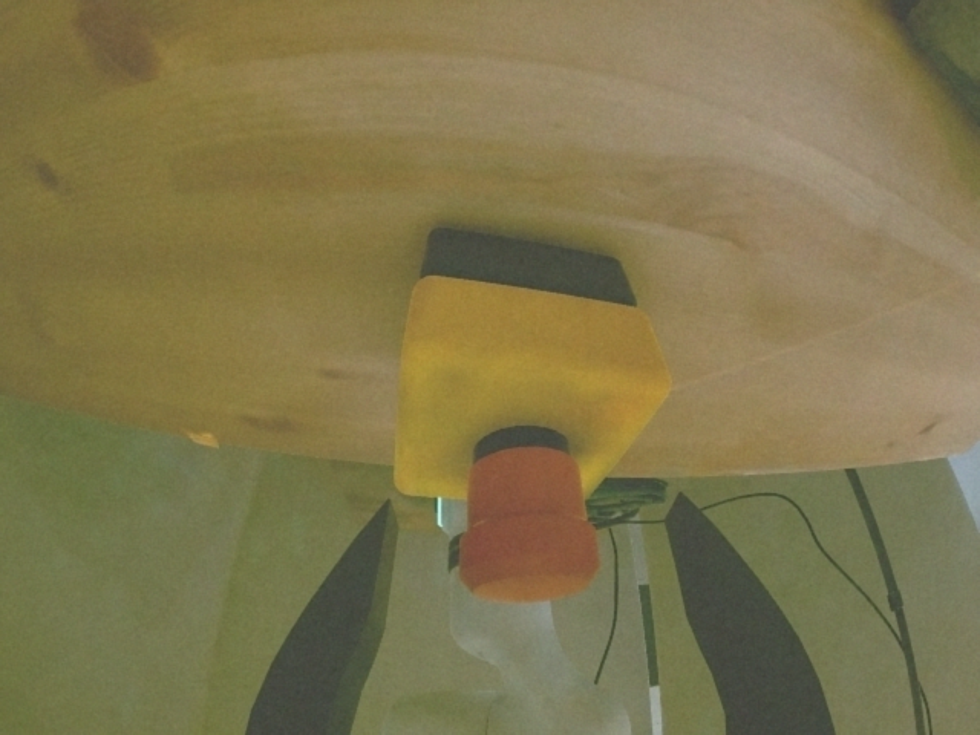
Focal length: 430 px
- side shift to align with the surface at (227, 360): 15 centimetres to the left
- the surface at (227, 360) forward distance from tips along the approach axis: 9 centimetres
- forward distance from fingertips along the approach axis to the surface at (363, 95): 7 centimetres
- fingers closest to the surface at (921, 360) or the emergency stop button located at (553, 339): the emergency stop button located at (553, 339)
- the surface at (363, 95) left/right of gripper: left
